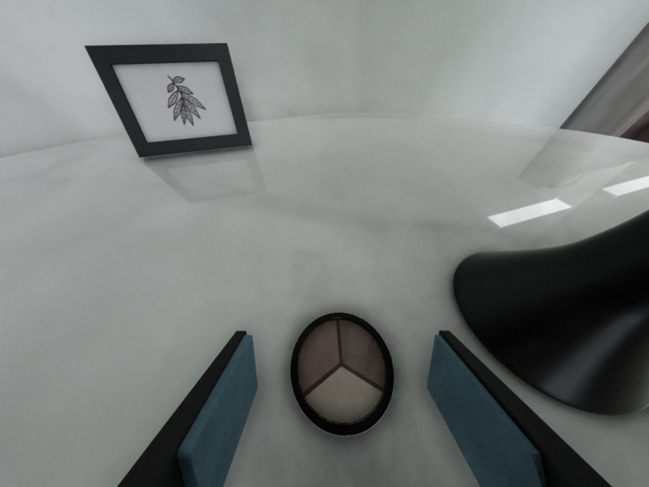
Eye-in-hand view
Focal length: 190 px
Q: Checking: how far is the round makeup pot at (357, 386) from my camera right now? Tell me briefly.
A: Depth: 8.6 cm.
Q: Point (633, 259) nearer to the lens than point (349, 266)? Write 1 for yes and 0 for no.
A: 1
Q: How much more distant from the viewpoint is point (525, 162) than point (284, 206)? Tell me briefly.
A: Roughly 6.2 cm farther from the camera.
Q: What depth does the camera see point (271, 341) at? Tell me briefly.
A: It's 11.6 cm away.
Q: Give me the range from the camera to point (546, 267). Tell me briefly.
A: 10.1 cm from the camera.
Q: Depth estimate for point (162, 110), please. Tell me briefly.
A: Roughly 25.5 cm from the viewpoint.
